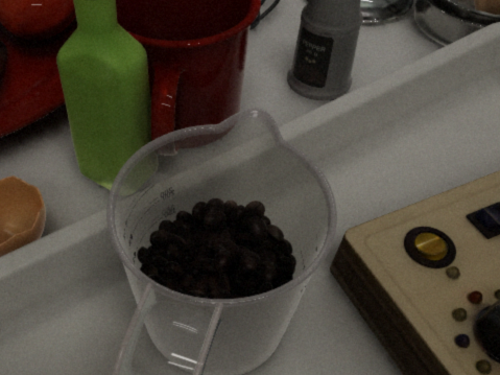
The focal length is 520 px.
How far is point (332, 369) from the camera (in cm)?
23.8
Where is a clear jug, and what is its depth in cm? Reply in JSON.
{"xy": [247, 333], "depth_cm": 19.0}
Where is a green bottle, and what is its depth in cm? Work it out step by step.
Position in the image: (97, 133)
Endpoints: (61, 84), (147, 67)
Size in pixels = √((147 - 61)² + (84 - 67)²) = 88 px
Physical size ≈ 4.5 cm
Distance from the camera = focal length × physical size / size in pixels = 520 × 4.5 / 88 = 26.6 cm
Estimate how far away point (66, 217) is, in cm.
29.8
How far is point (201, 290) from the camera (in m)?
0.211
